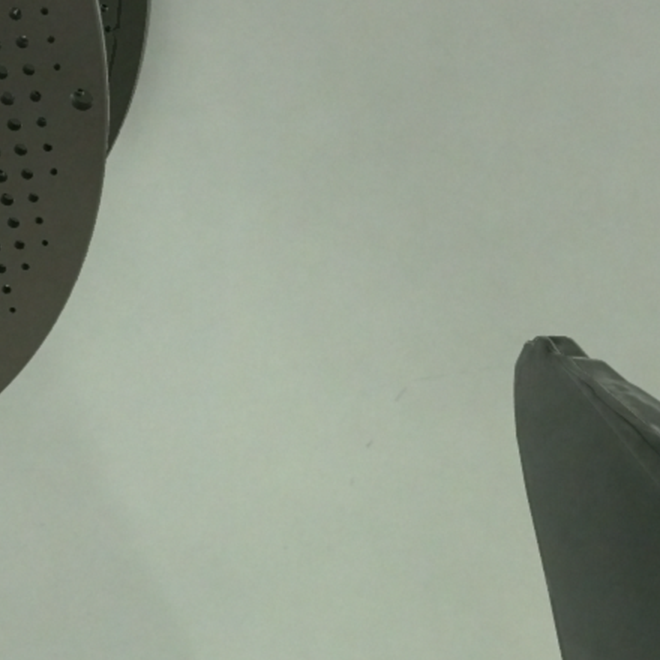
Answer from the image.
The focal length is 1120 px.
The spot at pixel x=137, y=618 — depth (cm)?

36 cm

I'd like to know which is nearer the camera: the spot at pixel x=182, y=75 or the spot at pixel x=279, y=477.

the spot at pixel x=182, y=75

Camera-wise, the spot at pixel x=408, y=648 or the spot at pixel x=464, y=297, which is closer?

the spot at pixel x=464, y=297

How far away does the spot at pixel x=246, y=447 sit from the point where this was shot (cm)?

32 cm

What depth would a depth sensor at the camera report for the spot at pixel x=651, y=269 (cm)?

28 cm

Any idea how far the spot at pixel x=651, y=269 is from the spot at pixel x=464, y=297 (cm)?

5 cm

